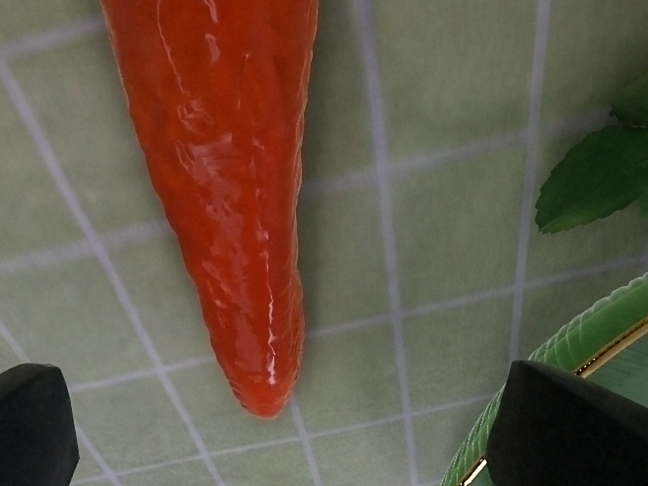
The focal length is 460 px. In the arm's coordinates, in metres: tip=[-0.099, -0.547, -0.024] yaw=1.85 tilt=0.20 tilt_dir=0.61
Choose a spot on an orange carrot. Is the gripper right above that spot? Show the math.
Orange carrot: at (251, 50)
Where the gripper would land: (277, 293)
Offset right in the picture ≈ -0.005 m
Offset up in the picture ≈ 0.051 m
Picture right, in the arm's axes = (cos(yaw), sin(yaw)) = (cos(1.85), sin(1.85)) = (-0.276, 0.961)
Picture up, in the arm's axes = (-sin(yaw), cos(yaw)) = (-0.961, -0.276)
Move = offset right × picture right + offset up × picture up = -0.005 × (-0.276, 0.961) + 0.051 × (-0.961, -0.276) = (-0.048, -0.019) m
Goal = tip + move = (-0.099, -0.547) + (-0.048, -0.019) = (-0.147, -0.566) m
Distance to move = √((-0.048)² + (-0.019)²) = 0.052 m
Lined up (within 0.02 m)? 0.052 ≥ 0.02, so no
